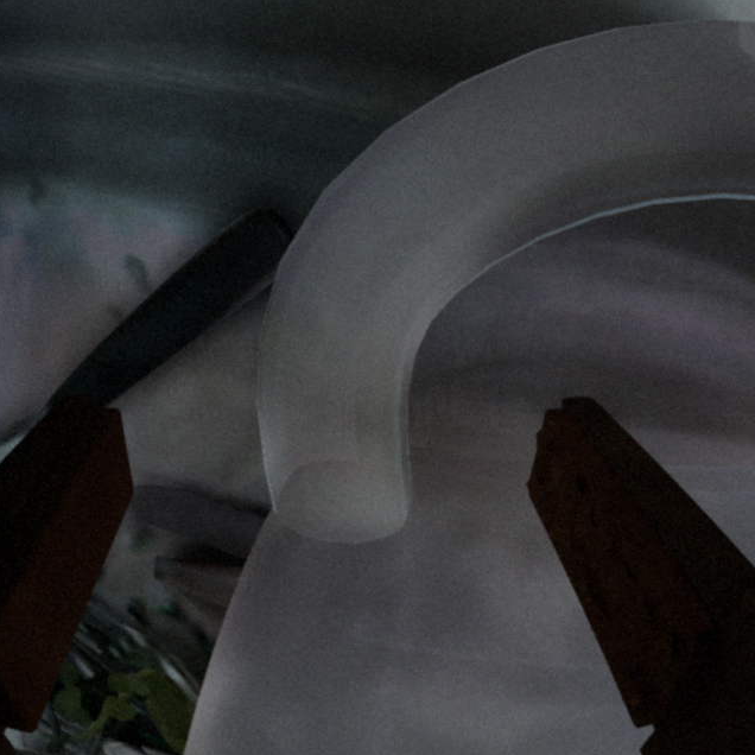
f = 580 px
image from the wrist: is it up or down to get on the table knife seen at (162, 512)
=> Move down in the image.
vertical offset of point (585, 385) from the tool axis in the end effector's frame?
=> You'd move 23 mm down.
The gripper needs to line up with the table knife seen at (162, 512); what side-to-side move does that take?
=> About 48 mm left.
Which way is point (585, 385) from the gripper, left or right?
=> Right, that's it.
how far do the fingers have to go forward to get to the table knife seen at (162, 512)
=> Approximately 82 mm.
